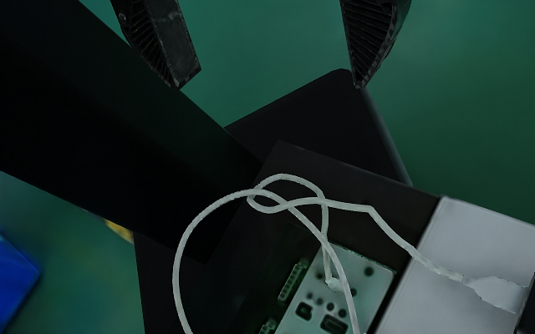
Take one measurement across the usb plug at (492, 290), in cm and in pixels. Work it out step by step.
True size ≈ 1.5 cm
Endpoints: (488, 303), (498, 277)
Apparent size = √((498 - 488)² + (303 - 277)²) = 28 px
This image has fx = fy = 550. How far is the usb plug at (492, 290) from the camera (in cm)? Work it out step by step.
Distance from the camera = focal length · true size / apparent size = 550 · 1.5 / 28 = 29.5 cm
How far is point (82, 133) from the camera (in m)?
0.571
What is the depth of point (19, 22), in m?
0.491
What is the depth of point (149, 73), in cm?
70.4
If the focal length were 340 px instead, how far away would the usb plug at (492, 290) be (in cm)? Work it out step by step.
Distance from the camera = focal length · true size / apparent size = 340 · 1.5 / 28 = 18.2 cm
